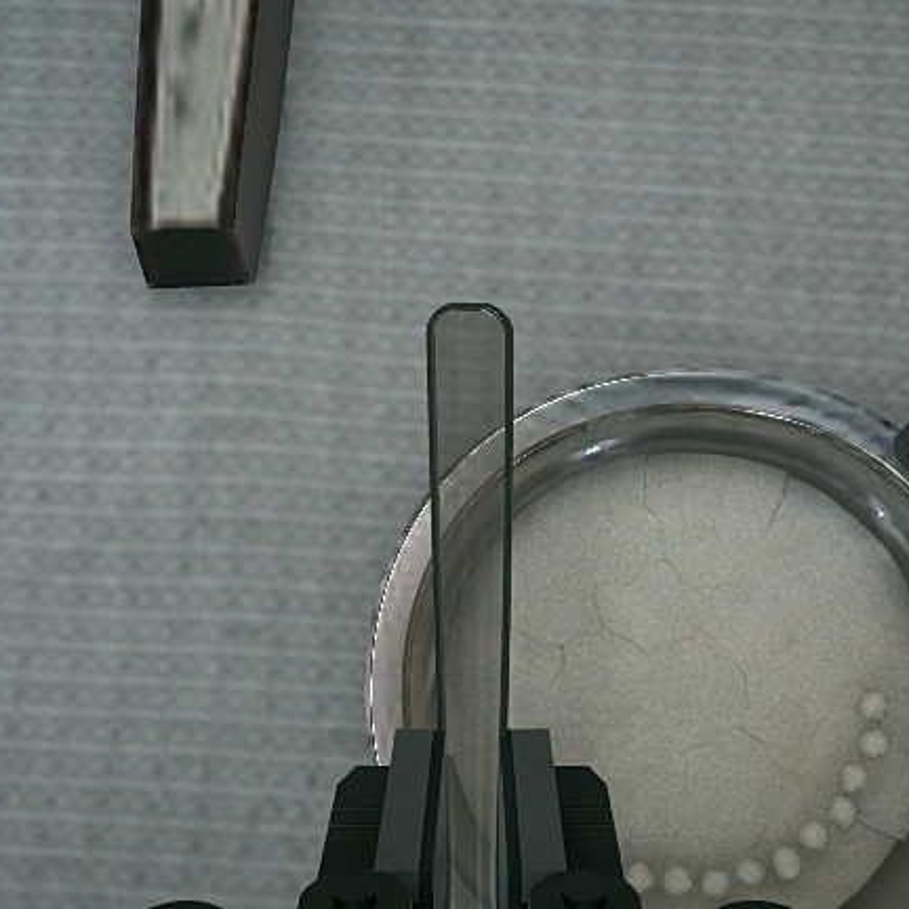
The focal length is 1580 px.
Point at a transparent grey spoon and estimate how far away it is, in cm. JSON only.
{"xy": [459, 623], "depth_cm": 20.3}
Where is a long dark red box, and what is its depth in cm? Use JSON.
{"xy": [196, 211], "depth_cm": 35.2}
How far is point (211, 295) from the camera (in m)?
0.38
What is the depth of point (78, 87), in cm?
39.1
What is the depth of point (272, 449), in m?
0.37
